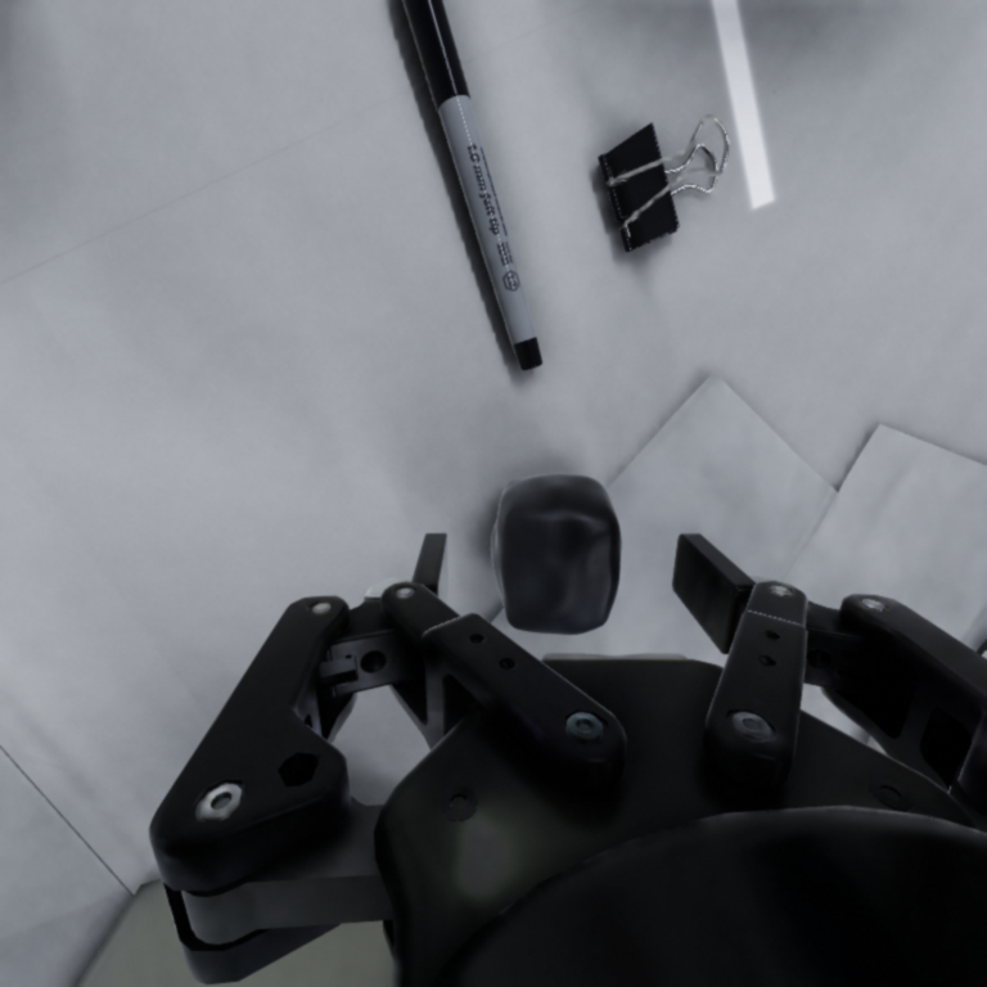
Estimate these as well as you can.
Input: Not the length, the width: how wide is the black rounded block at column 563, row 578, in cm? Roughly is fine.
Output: I'd put it at 5cm.
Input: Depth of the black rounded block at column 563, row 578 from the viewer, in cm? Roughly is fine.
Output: 16cm, roughly.
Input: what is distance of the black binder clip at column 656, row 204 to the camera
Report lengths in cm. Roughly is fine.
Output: Estimated at 16cm.
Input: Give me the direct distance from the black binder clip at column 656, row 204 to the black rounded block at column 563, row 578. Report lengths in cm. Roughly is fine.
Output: 13cm
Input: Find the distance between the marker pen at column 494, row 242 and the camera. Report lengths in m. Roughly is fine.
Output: Somewhere near 0.16m.
